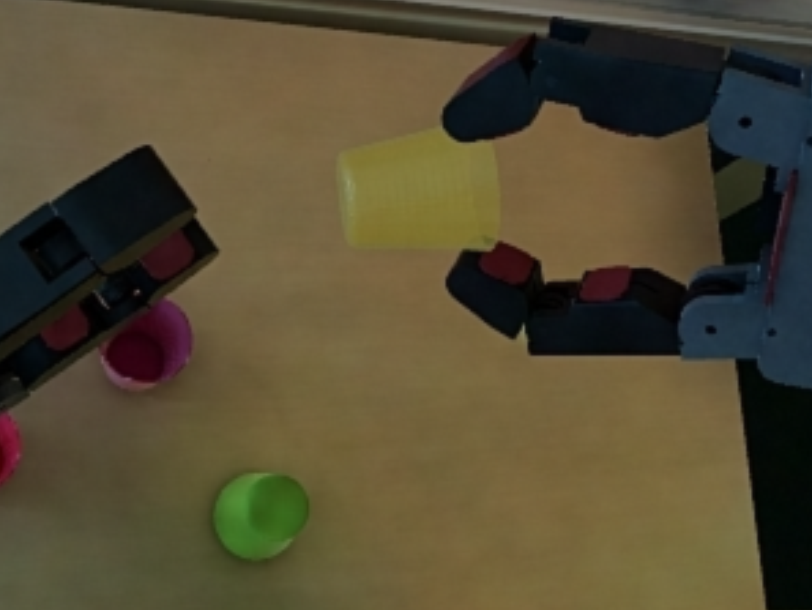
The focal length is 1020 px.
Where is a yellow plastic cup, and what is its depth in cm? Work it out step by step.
Pixel: (408, 198)
Endpoints: (339, 188), (500, 188)
Apparent span = 500 - 339 = 161 px
Real span ~ 8.8 cm
Depth = focal length * real span / apparent span = 1020 * 8.8 / 161 = 55.8 cm
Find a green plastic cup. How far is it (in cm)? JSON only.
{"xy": [250, 512], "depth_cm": 82.8}
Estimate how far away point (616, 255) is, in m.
1.106
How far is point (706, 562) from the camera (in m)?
1.059
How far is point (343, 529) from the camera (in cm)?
93.7
